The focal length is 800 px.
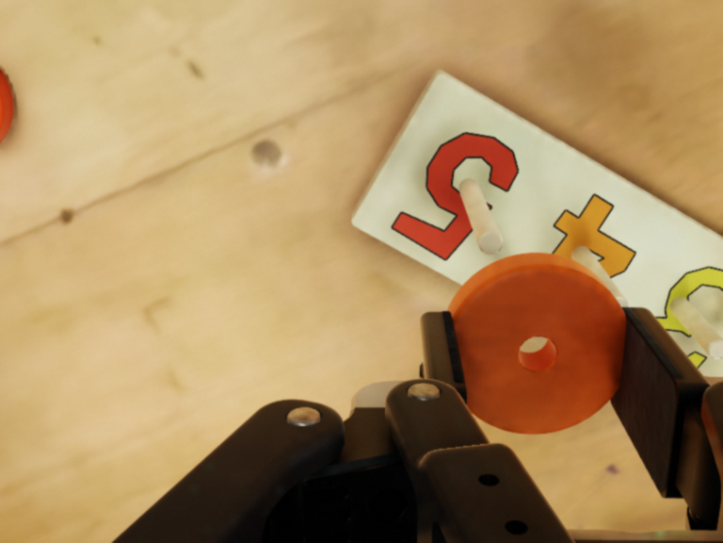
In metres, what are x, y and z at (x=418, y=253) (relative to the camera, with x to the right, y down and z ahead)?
(0.018, -0.006, 0.250)

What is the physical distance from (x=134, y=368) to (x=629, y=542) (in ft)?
0.713

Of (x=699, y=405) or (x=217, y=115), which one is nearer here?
(x=699, y=405)

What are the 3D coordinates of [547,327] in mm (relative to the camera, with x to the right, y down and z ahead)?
(37, 11, 159)

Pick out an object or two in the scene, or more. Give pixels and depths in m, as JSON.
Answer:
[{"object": "orange disc", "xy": [500, 380], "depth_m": 0.163}]

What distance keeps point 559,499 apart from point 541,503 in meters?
0.220

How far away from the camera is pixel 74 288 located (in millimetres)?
270

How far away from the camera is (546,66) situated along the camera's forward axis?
0.790 ft

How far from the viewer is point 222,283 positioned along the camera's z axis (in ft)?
0.880

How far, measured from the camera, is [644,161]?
250 mm

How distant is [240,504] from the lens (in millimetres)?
99

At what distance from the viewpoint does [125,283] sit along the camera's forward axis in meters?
0.269

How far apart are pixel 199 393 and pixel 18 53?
0.126 meters

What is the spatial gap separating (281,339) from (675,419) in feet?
0.539

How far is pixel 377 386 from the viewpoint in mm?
139

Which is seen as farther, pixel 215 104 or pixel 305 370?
pixel 305 370

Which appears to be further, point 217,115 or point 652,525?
point 652,525

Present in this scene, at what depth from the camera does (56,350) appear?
27.8 cm
